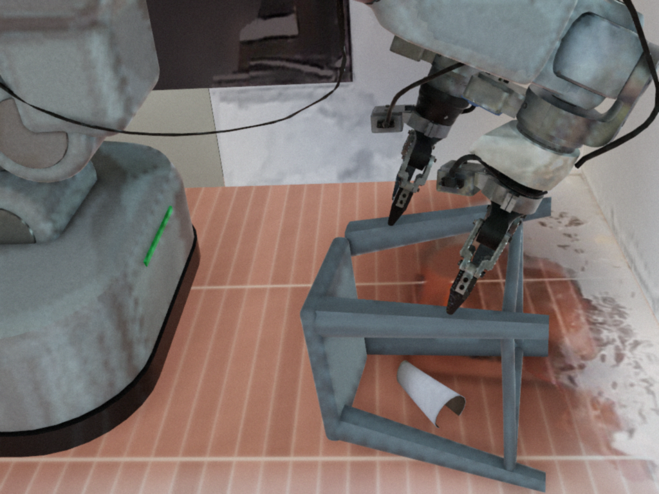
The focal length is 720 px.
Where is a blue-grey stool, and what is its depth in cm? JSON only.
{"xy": [332, 356], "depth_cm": 95.6}
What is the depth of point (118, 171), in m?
1.176
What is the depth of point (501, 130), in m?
0.708
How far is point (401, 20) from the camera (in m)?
0.545
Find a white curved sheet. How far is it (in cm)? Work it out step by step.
Position in the image: (429, 390)
Endpoints: (418, 407), (436, 380)
Apparent size = sqrt((436 - 418)^2 + (407 - 380)^2) = 32 px
Real size ≈ 4.7 cm
Depth = focal length * real size / apparent size = 720 * 4.7 / 32 = 105.8 cm
